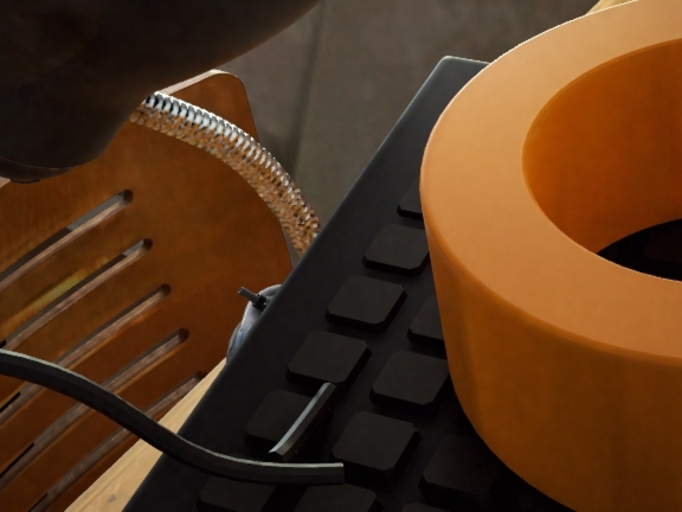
Q: How far is the spot at (677, 404) from me, looking through this camera in cm? Round it.
A: Around 27 centimetres.
Q: What is the true 3D distance from the spot at (455, 160) to the spot at (677, 404) in cm? Round it.
A: Around 7 centimetres.
Q: Is the spot at (455, 160) more than 14 centimetres from where the picture was taken?
A: Yep.
Q: farther from camera: the spot at (420, 107) than the spot at (571, 409)?
A: Yep.
Q: Which is further off, the spot at (321, 130) or the spot at (356, 386)?
A: The spot at (321, 130).
